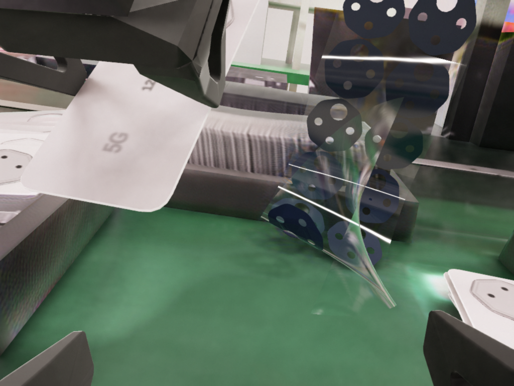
(1) What's the forward offset of point column 57, row 150 from the fingertips along the tool axis, in millimetres?
Solution: 108 mm
(2) Estimate the sideways and vertical offset of the clear film strip located at column 355, row 129 from the gripper's line of sight. (Unit: millimetres)
Solution: 63 mm to the right, then 11 mm up
(3) Before grasping point column 84, row 108, does the gripper need to go left? Write 1 for yes and 0 for no.
Solution: 1
(4) how much do we translate the arm in the plane at right angles to the fingers to target point column 57, row 150
(Unit: millimetres)
Solution: 91 mm to the left, then 16 mm up
(5) Left or right of the claw is point column 7, row 325?
Solution: left
